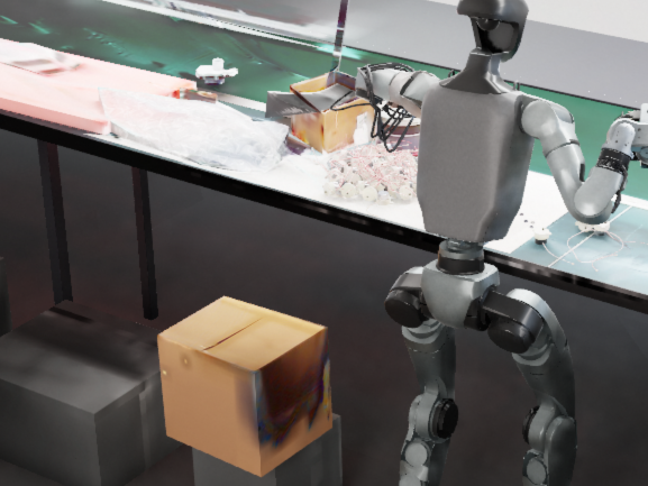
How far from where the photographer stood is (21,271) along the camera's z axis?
5084mm

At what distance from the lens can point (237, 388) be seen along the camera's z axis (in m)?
3.579

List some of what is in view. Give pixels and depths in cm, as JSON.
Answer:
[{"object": "pink rectangular slab", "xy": [35, 84], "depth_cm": 430.6}, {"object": "brown cardboard box", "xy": [233, 373], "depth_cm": 357.0}, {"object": "clear plastic bag", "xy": [206, 121], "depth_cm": 395.9}]

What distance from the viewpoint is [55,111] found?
4139mm

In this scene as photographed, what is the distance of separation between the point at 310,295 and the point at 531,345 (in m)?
1.585

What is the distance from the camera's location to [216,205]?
17.936 ft

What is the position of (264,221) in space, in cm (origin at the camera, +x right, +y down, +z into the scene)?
(-18.4, -6.6, 535.0)

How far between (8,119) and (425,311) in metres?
1.345

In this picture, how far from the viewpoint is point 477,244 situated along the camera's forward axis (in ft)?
10.907

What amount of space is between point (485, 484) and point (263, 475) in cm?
62.5

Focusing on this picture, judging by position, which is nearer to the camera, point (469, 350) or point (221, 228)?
point (469, 350)

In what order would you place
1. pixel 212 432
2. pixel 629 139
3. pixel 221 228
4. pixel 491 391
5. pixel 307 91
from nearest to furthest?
pixel 629 139, pixel 212 432, pixel 307 91, pixel 491 391, pixel 221 228

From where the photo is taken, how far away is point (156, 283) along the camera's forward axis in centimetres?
498.6

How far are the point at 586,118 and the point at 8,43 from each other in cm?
155.2

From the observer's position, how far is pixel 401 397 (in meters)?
4.366

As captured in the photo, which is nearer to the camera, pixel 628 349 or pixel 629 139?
pixel 629 139

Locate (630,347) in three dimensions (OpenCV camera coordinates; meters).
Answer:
(0.812, 0.277, 4.568)

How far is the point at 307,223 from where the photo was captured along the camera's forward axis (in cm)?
532.6
